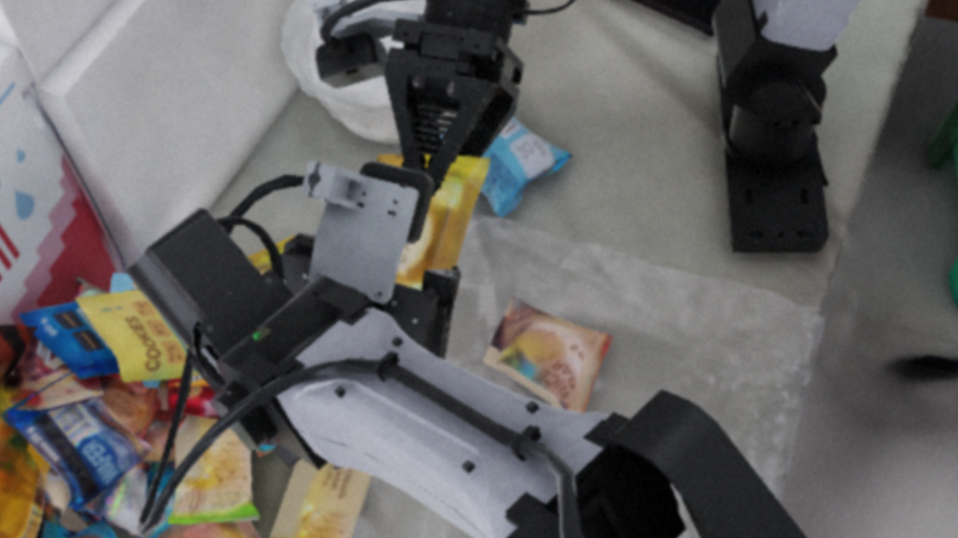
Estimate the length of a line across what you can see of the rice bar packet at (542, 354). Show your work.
Real size ≈ 8.1 cm
Edge pixels: (494, 335), (597, 376)
Apparent size = √((597 - 494)² + (376 - 335)²) = 111 px
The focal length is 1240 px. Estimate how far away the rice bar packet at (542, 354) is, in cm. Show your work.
Distance from the camera = focal length × real size / apparent size = 1240 × 8.1 / 111 = 90.5 cm
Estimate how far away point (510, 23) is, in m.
0.776
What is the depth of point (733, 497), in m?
0.413
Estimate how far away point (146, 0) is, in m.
0.860
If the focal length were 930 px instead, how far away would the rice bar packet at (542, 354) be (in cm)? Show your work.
Distance from the camera = focal length × real size / apparent size = 930 × 8.1 / 111 = 67.9 cm
